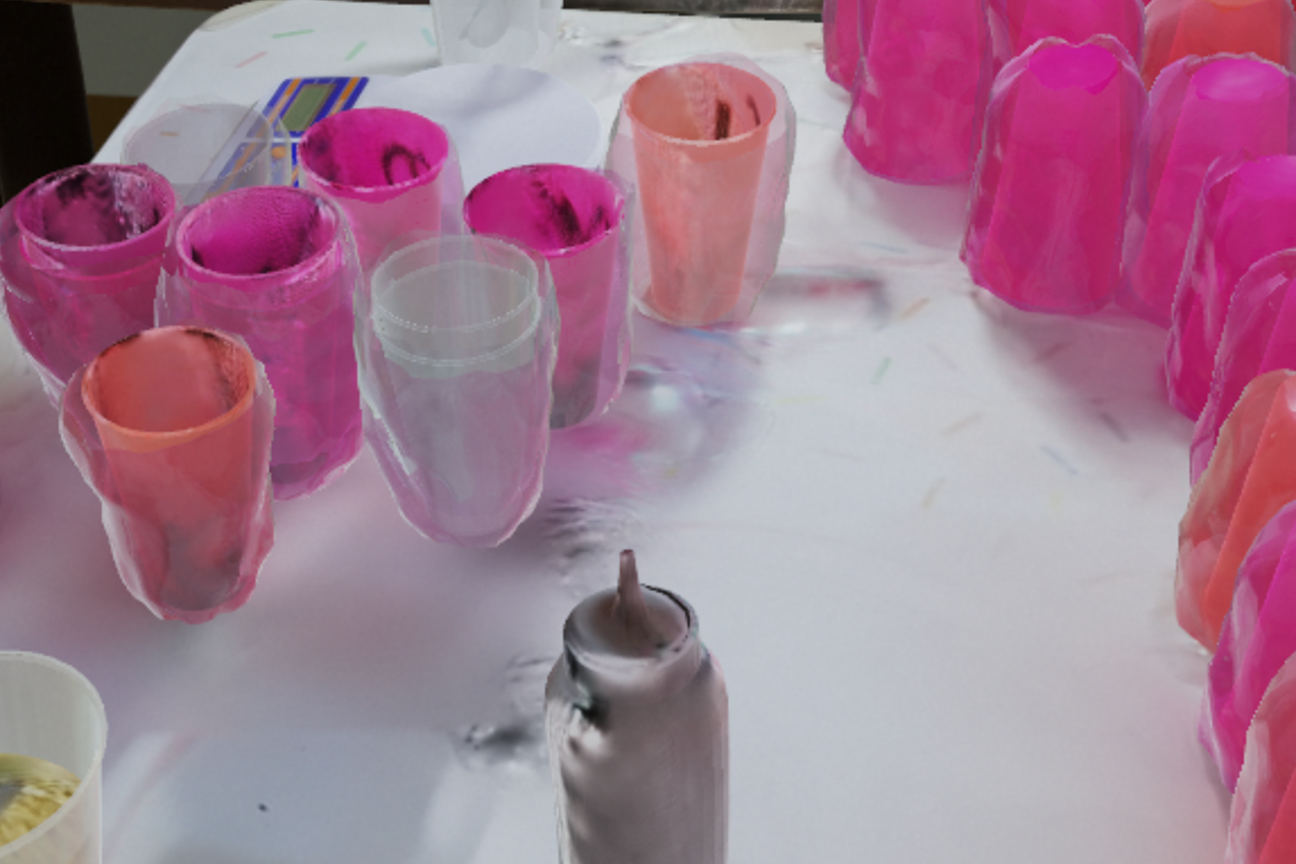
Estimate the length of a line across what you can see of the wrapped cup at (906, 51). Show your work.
True size ≈ 6.9 cm
Endpoints: (859, 47), (992, 60)
Size in pixels = √((992 − 859)² + (60 − 47)²) = 134 px
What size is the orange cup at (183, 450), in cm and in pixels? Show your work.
True size ≈ 12.9 cm
Endpoints: (133, 334), (248, 601)
Size in pixels = √((248 − 133)² + (601 − 334)²) = 291 px
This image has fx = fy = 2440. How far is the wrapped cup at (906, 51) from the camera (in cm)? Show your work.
Depth = focal length × true size / size in pixels = 2440 × 6.9 / 134 = 125.6 cm
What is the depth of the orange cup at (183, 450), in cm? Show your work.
Depth = focal length × true size / size in pixels = 2440 × 12.9 / 291 = 108.2 cm
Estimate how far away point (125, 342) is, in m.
1.061
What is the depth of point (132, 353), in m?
1.065
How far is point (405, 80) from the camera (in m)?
1.372
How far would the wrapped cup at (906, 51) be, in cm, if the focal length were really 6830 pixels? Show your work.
Depth = focal length × true size / size in pixels = 6830 × 6.9 / 134 = 351.7 cm
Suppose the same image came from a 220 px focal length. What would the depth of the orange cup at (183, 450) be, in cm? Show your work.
Depth = focal length × true size / size in pixels = 220 × 12.9 / 291 = 9.8 cm
